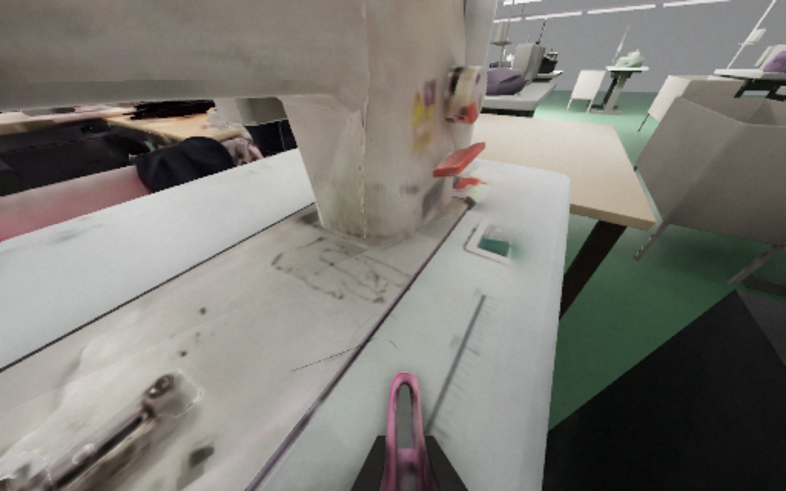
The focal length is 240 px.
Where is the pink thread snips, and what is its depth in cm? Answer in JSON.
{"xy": [398, 471], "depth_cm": 10.4}
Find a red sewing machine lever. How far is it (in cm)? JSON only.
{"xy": [459, 166], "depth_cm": 19.2}
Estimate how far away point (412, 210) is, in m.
0.240
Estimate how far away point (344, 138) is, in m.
0.175
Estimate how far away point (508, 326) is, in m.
0.169
